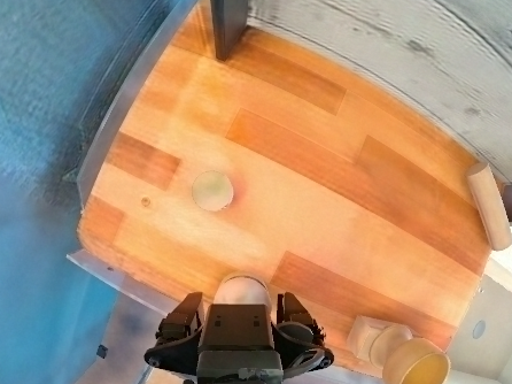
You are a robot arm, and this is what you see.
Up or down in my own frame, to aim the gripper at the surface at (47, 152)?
For pointing at the surface at (47, 152), the required vertical shift in the end effector's frame is up.

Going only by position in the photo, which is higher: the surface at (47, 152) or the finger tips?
In the photo, the surface at (47, 152) appears higher than the finger tips.

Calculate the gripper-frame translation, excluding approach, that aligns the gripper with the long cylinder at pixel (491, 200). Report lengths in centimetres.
The move is 24.0 centimeters to the right and 7.5 centimeters up.

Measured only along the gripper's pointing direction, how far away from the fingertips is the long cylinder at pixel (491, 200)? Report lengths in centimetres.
About 1.5 centimeters along the axis.

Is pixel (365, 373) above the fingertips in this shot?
No.

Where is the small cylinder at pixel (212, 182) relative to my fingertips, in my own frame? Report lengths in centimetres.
Travel 1.8 centimeters to the left, 8.6 centimeters up and 1.3 centimeters forward.

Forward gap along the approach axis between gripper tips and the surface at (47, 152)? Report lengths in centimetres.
4.9 centimeters in the pointing direction.

